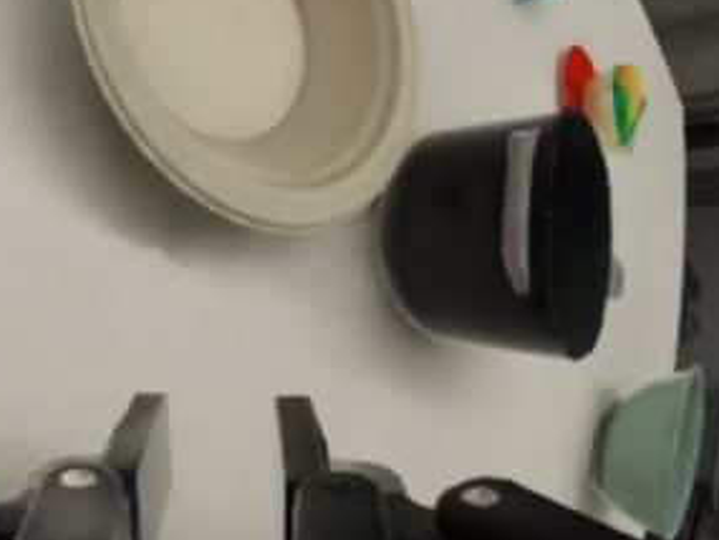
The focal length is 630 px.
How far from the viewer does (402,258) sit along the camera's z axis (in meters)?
0.275

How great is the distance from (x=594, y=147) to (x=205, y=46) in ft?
0.652

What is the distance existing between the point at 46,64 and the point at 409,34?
0.148 m

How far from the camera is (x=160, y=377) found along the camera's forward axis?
202 millimetres

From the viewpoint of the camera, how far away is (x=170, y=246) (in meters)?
0.205

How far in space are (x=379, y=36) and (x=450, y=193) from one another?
7.1 centimetres

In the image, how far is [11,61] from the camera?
15.8 centimetres

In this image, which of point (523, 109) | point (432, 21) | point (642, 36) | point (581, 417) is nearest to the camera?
point (432, 21)

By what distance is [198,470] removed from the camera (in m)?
0.214

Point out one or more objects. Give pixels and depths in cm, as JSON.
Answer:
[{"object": "beige bowl", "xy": [261, 82], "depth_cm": 23.4}, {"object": "mint green bowl", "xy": [662, 437], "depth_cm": 48.6}, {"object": "black pot", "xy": [470, 210], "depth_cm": 25.3}]

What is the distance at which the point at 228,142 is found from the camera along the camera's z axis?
221mm

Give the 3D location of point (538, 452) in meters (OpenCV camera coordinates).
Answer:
(0.138, 0.137, 0.453)

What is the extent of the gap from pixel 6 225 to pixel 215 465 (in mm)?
115

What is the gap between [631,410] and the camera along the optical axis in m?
0.529

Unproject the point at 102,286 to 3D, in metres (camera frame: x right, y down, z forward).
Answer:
(-0.080, 0.006, 0.185)

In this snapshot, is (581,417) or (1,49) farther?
(581,417)

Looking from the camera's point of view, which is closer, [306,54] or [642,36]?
[306,54]

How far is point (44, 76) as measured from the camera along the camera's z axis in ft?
0.547
